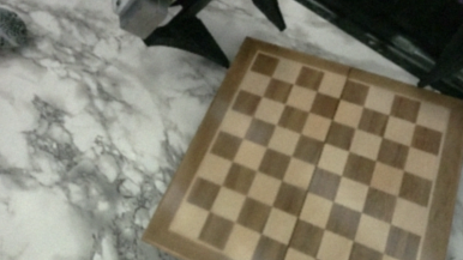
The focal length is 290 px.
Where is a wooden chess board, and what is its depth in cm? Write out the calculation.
Position in the image: (294, 131)
Endpoints: (201, 121), (448, 240)
Size in pixels = √((448 − 201)² + (240 − 121)²) = 274 px
Actual size ≈ 28.9 cm
Distance = focal length × actual size / size in pixels = 290 × 28.9 / 274 = 30.6 cm
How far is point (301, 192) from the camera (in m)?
0.310
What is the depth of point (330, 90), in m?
0.353
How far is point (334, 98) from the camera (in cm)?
34.9
